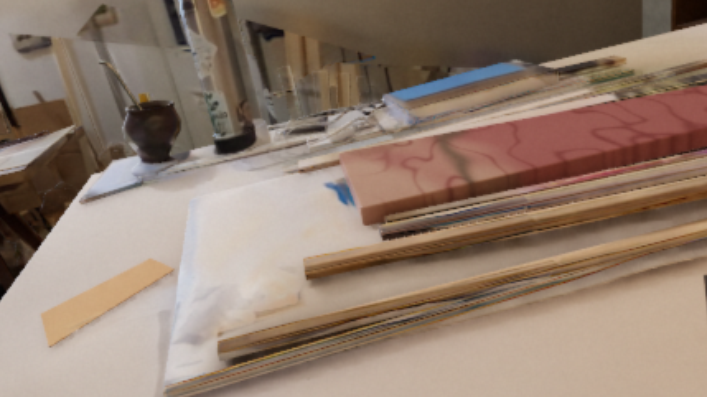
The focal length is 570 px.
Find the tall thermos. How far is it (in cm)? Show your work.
Location: (216, 30)
Opposite edges: (197, 76), (248, 62)
Span in the image = √((248 − 197)² + (76 − 62)²) = 53 px
True span ≈ 8.2 cm
Depth = focal length × true span / span in the image = 570 × 8.2 / 53 = 88.2 cm
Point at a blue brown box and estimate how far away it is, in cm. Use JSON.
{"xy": [508, 79], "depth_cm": 88.8}
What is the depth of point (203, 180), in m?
0.853
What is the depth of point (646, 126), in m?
0.574
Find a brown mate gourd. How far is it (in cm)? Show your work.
Location: (157, 117)
Opposite edges: (125, 119), (174, 104)
Span in the image = √((174 − 125)² + (119 − 104)²) = 51 px
True span ≈ 7.8 cm
Depth = focal length × true span / span in the image = 570 × 7.8 / 51 = 87.2 cm
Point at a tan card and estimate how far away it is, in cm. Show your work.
Location: (89, 308)
Opposite edges: (44, 331), (157, 261)
Span in the image = √((157 − 44)² + (331 − 261)²) = 133 px
True span ≈ 12.8 cm
Depth = focal length × true span / span in the image = 570 × 12.8 / 133 = 54.9 cm
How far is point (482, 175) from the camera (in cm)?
54.1
